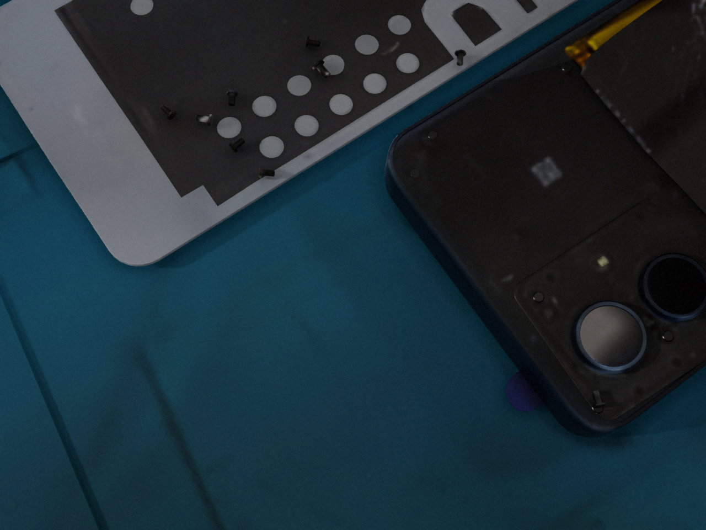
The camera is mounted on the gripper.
(1) How far away from the viewer does the spot at 97,377 sit, in inches? Answer in a sentence.
Solution: It's roughly 6.7 inches from the lens.
(2) How far away from the viewer does the spot at 78,123 sit, in inches? Answer in a sentence.
Solution: It's roughly 7.2 inches from the lens.
(3) How far away from the viewer does the spot at 385,365 sit, in inches? Answer in a sentence.
Solution: It's roughly 6.8 inches from the lens.
(4) How far away from the viewer does the spot at 315,352 sit, in inches? Answer in a sentence.
Solution: It's roughly 6.8 inches from the lens.
